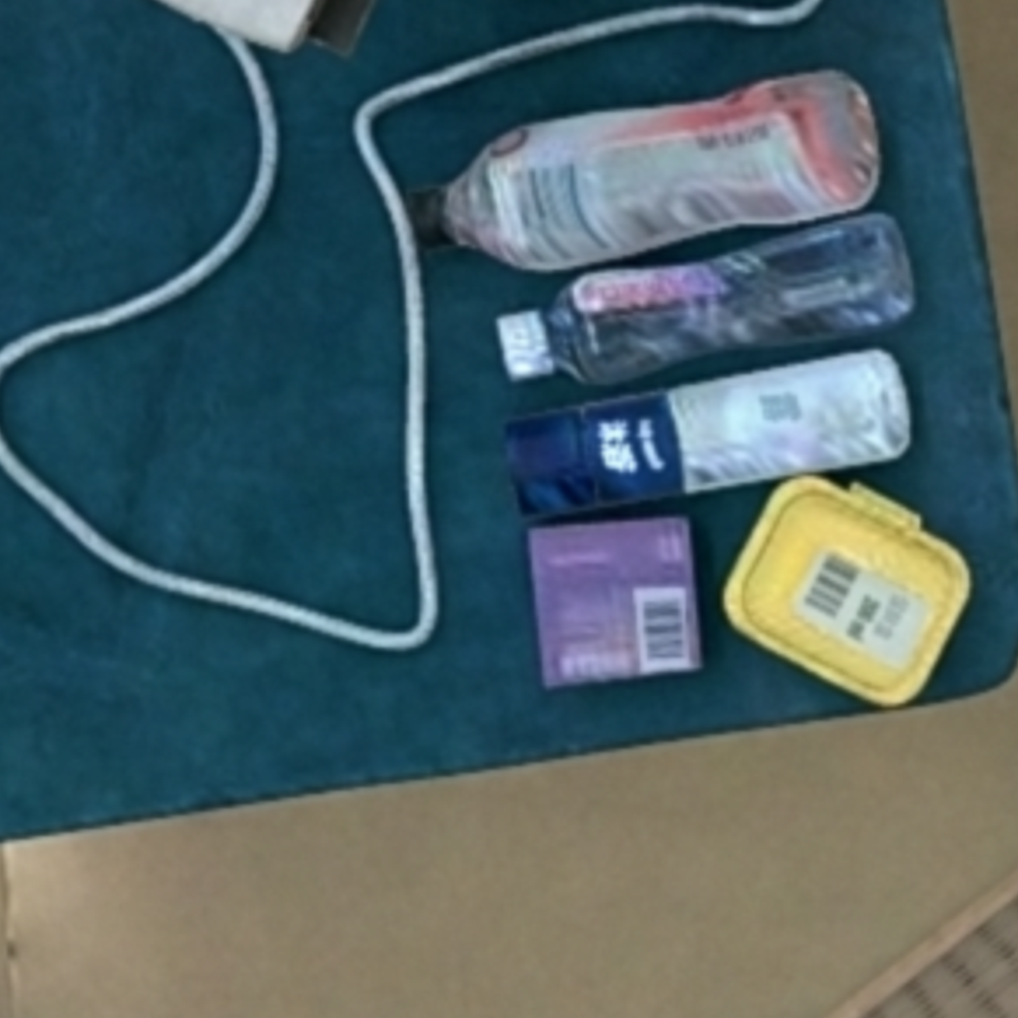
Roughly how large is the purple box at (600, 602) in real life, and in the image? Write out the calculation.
Real span ≈ 7.0 cm
Endpoints: (535, 609), (695, 593)
Span in the image = √((695 − 535)² + (609 − 593)²) = 161 px
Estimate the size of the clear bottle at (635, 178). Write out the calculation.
Real span ≈ 19.1 cm
Endpoints: (451, 215), (874, 131)
Span in the image = √((874 − 451)² + (215 − 131)²) = 431 px
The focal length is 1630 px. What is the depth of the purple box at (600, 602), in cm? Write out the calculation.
Depth = focal length × real span / span in the image = 1630 × 7.0 / 161 = 70.9 cm
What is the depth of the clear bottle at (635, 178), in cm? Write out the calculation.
Depth = focal length × real span / span in the image = 1630 × 19.1 / 431 = 72.2 cm
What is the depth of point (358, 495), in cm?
74.7
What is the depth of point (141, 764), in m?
0.725
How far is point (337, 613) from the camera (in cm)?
73.9
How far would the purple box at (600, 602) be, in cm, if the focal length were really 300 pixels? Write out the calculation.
Depth = focal length × real span / span in the image = 300 × 7.0 / 161 = 13.0 cm
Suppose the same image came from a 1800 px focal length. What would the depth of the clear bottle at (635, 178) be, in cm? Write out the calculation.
Depth = focal length × real span / span in the image = 1800 × 19.1 / 431 = 79.8 cm
